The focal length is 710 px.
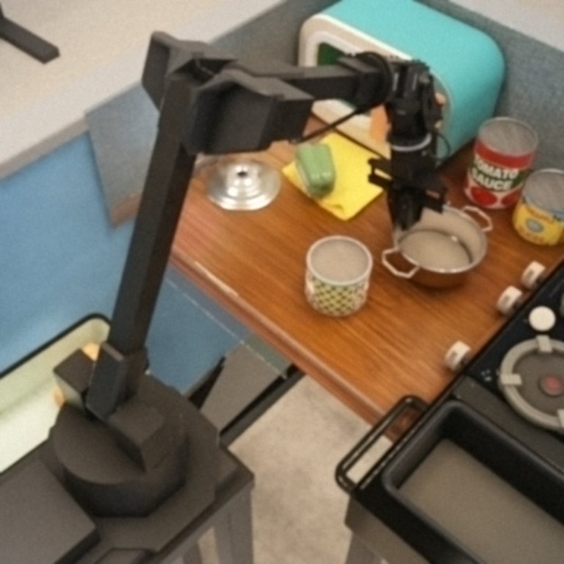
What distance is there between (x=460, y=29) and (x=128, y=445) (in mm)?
597

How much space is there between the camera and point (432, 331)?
28.62 inches

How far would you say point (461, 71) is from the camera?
782 millimetres

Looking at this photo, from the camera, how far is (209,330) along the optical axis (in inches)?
44.65

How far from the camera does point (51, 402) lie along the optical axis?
29.06 inches

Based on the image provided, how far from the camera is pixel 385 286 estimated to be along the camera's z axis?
765mm

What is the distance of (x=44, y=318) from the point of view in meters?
0.81

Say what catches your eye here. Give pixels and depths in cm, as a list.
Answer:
- silver pot lid [243, 181]: 84.2 cm
- tomato sauce can [485, 185]: 82.1 cm
- green pepper [318, 176]: 81.5 cm

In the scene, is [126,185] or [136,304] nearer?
[136,304]

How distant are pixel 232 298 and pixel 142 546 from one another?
0.27 m

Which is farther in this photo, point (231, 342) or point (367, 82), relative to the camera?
point (231, 342)

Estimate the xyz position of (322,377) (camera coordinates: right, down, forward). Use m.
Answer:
(0.040, 0.095, 0.708)

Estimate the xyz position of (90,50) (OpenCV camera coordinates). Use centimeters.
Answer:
(-61.2, -74.2, 228.7)

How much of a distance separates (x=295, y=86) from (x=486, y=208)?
41.9cm

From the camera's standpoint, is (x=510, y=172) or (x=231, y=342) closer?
(x=510, y=172)

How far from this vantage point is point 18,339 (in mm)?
799

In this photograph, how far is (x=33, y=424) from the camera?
72.2 cm

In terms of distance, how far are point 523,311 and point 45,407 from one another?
0.49 m
